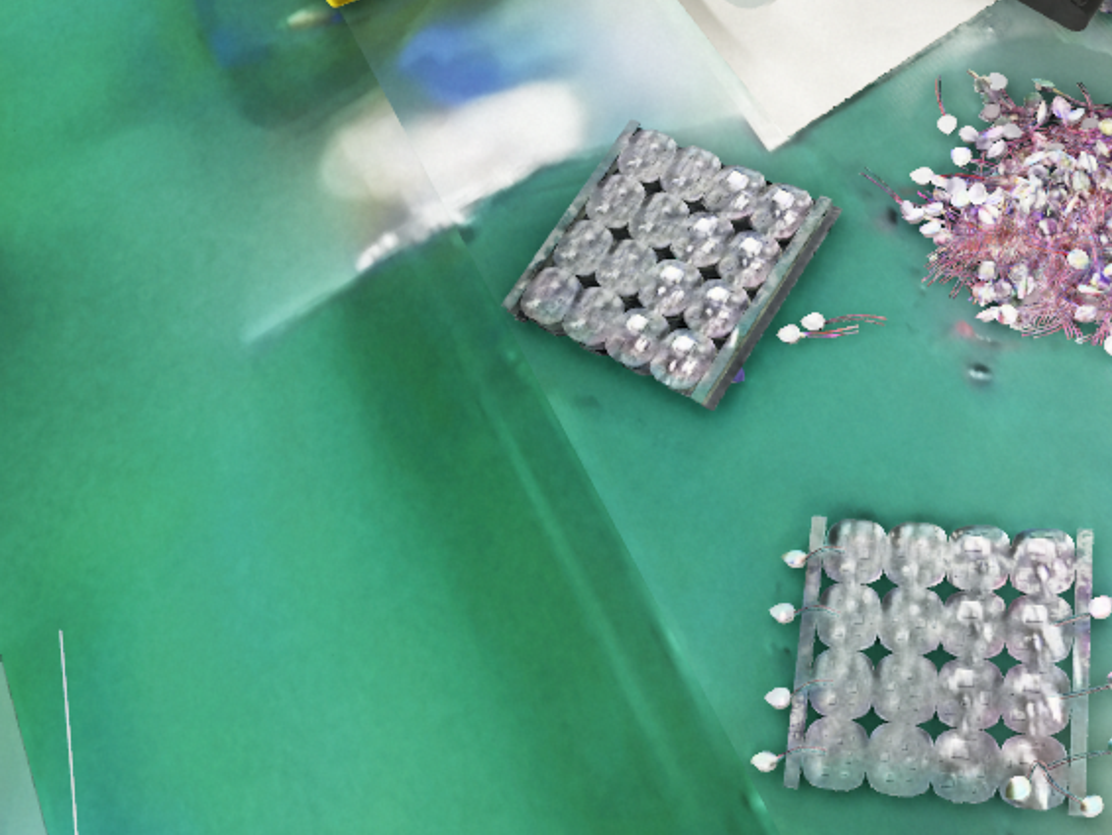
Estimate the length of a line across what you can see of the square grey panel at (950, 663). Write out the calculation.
Physical span ≈ 10.1 cm
Opposite edges: (937, 793), (964, 526)
Span in the image = √((964 − 937)² + (793 − 526)²) = 268 px
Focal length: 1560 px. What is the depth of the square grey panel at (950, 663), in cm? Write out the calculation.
Depth = focal length × physical span / span in the image = 1560 × 10.1 / 268 = 58.8 cm
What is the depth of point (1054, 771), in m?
0.55
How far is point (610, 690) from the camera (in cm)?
60.9
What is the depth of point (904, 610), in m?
0.58
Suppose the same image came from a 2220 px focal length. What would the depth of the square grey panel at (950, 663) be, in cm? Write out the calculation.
Depth = focal length × physical span / span in the image = 2220 × 10.1 / 268 = 83.7 cm
